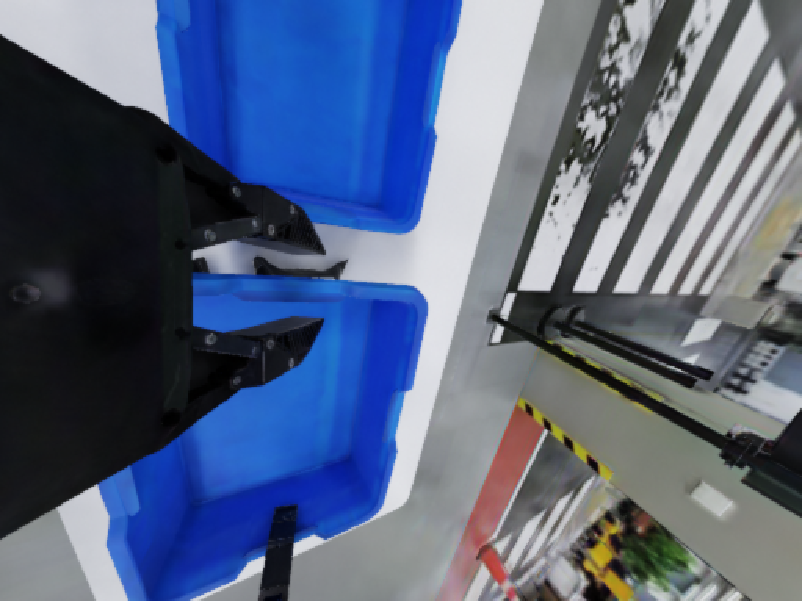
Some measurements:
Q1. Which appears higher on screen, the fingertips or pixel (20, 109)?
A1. In the image, pixel (20, 109) appears higher than the fingertips.

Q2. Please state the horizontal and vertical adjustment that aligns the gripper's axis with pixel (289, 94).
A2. Aligning the claw with pixel (289, 94) in the tool frame takes 6.3 cm to the left and 20.9 cm up.

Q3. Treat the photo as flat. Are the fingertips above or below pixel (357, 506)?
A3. The fingertips appear above pixel (357, 506) in the photo.

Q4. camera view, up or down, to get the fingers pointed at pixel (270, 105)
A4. Nudge it up.

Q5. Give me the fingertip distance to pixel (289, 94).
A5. I estimate 23.4 cm.

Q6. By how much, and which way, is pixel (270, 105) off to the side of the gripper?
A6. 8.1 cm to the left, roughly.

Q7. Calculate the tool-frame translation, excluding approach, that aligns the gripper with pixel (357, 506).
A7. The offset is 0.0 cm to the right and 28.6 cm down.

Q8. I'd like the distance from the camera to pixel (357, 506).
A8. About 32.1 cm from the camera.

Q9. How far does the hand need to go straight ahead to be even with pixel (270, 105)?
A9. Pixel (270, 105) is 7.8 cm ahead.

